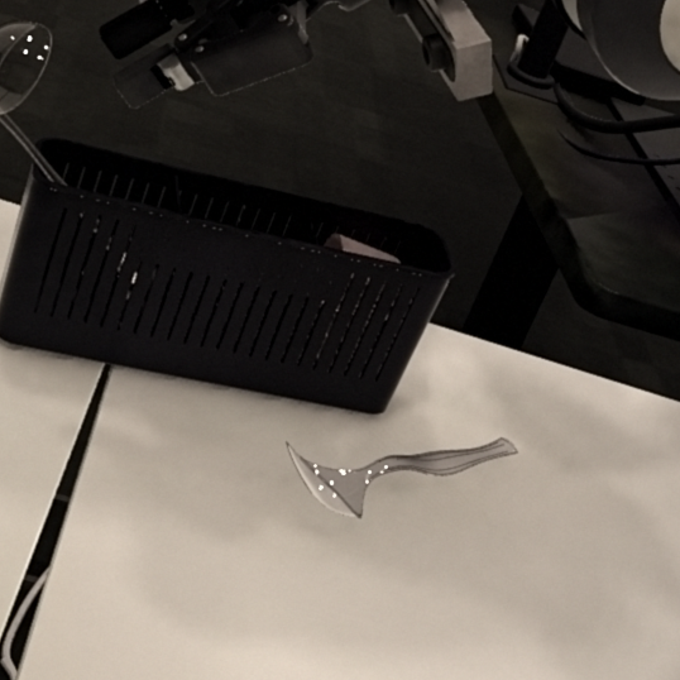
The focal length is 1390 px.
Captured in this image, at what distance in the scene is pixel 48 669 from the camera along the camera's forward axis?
630 mm

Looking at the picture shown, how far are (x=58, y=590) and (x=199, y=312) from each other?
0.689ft

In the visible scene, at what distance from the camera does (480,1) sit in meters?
1.686

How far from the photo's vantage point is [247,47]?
69.2cm

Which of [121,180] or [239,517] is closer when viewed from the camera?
[239,517]

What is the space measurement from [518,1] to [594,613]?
44.16 inches

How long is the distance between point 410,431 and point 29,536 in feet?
0.924

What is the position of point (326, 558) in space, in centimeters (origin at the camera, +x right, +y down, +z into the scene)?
(-0.7, 11.7, 75.9)

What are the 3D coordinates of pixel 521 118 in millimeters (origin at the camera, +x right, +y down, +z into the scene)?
(180, -219, 1360)

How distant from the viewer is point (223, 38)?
2.299 feet

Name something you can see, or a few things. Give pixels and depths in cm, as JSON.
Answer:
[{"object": "clear spoon", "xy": [29, 46], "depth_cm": 70.9}, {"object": "black basket", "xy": [202, 310], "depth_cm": 82.3}]

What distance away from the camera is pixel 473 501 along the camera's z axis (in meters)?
0.851

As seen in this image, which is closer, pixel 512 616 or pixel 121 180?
pixel 512 616

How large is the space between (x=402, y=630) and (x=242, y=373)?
0.200 m

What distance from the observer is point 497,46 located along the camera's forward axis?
154.6 centimetres

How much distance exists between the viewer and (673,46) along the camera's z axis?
66.9 centimetres

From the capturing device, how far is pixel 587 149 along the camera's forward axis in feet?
4.351
